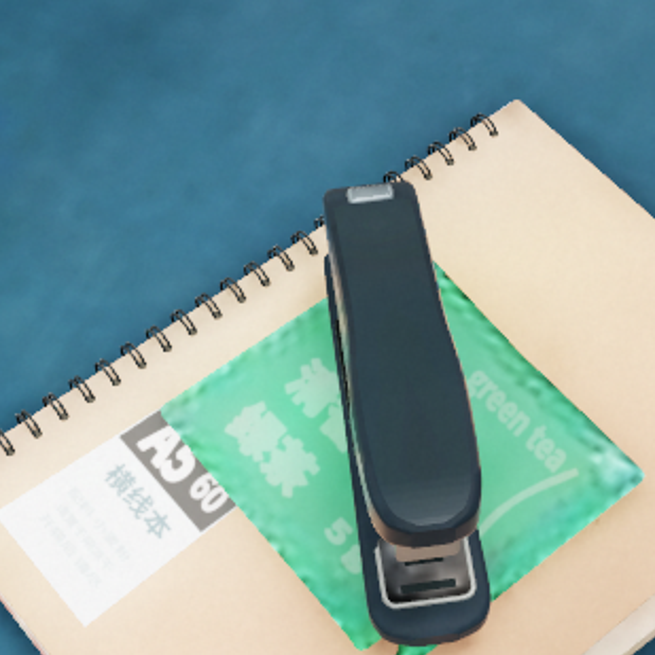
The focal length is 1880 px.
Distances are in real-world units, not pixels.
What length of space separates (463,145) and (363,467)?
153mm

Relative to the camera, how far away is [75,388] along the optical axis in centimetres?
51.8

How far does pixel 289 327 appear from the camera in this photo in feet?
1.722

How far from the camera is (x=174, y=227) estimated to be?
0.557 meters

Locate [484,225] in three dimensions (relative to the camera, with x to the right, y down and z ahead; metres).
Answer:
(0.046, -0.030, 0.545)

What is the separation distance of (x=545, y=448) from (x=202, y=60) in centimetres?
17.9

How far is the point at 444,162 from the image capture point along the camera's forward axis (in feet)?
1.832

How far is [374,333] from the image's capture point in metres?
0.462

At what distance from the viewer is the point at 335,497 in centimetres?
49.2

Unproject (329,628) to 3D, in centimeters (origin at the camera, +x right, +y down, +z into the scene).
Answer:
(0.1, 7.6, 47.5)

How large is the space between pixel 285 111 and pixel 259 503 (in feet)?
0.470

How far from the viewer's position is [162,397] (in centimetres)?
51.5

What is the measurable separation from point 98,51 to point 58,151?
4.1cm

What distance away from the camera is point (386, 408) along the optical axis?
44.8 centimetres

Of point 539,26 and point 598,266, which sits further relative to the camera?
point 539,26

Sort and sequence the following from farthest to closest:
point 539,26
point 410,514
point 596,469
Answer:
point 539,26
point 596,469
point 410,514

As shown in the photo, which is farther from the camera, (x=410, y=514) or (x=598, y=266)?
(x=598, y=266)
